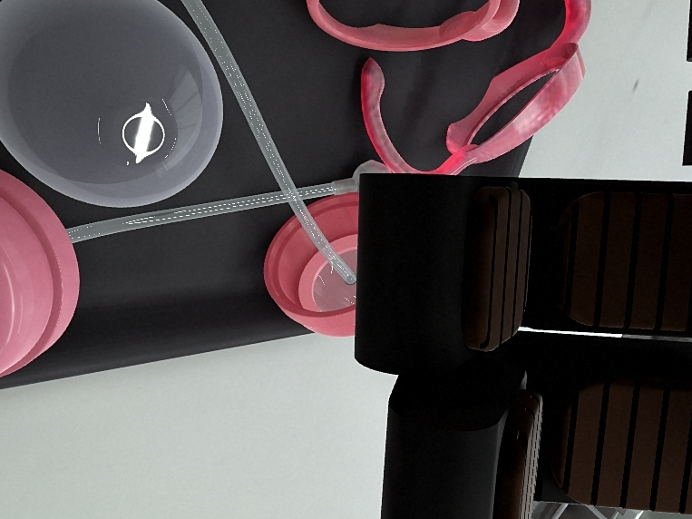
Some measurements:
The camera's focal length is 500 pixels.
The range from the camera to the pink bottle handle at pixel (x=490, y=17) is 162 millimeters.
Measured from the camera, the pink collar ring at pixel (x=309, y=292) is 209 millimeters away.
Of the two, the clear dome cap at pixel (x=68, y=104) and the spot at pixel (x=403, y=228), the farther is the clear dome cap at pixel (x=68, y=104).
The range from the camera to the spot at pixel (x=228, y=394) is 243 millimeters.
